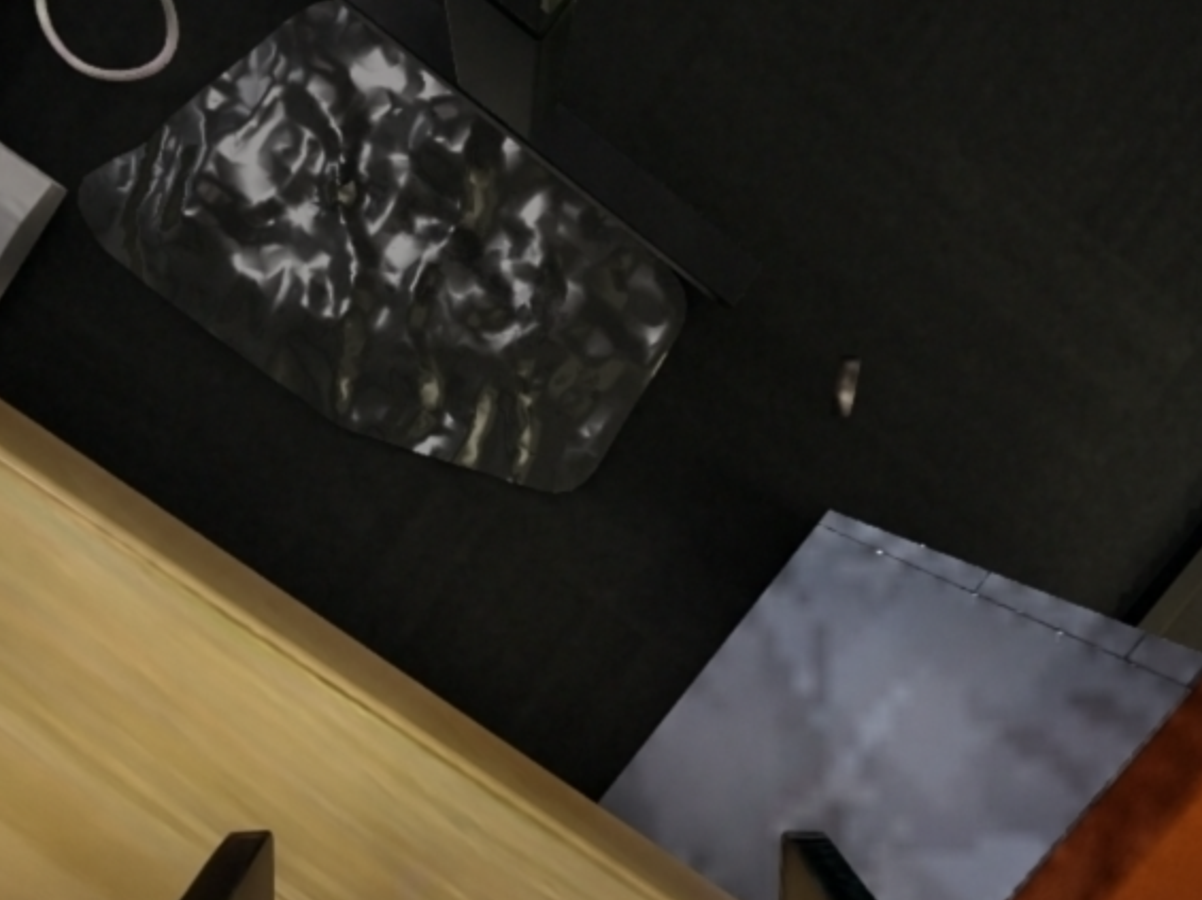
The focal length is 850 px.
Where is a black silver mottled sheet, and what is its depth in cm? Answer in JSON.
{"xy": [424, 213], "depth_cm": 86.2}
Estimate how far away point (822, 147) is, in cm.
86.8
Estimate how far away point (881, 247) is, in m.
0.88
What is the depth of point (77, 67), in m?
0.83
